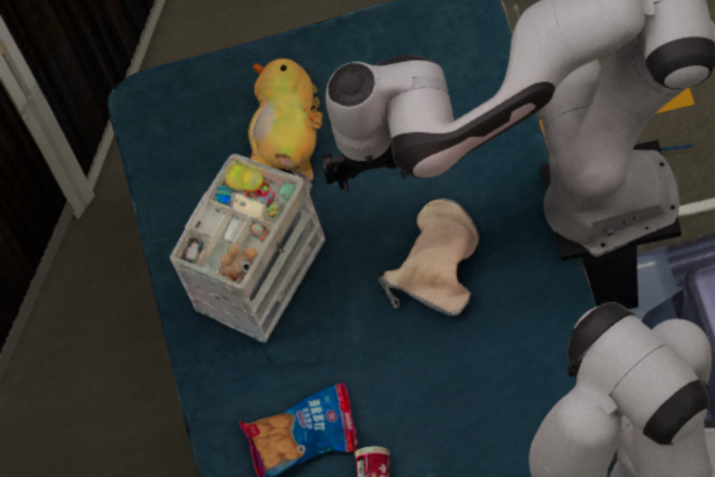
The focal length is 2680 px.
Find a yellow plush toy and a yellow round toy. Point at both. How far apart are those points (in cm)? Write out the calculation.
Yellow plush toy: pixel (280, 141), depth ≈ 448.4 cm
Yellow round toy: pixel (249, 176), depth ≈ 427.2 cm
Offset across the image ≈ 7.7 cm
Depth offset = 448.4 - 427.2 = 21.2 cm
Distance = √(offset across the image² + depth offset²) = √(7.7² + 21.2²) = 22.6 cm
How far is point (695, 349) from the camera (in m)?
3.695
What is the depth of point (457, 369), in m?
4.394
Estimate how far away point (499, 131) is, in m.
3.883
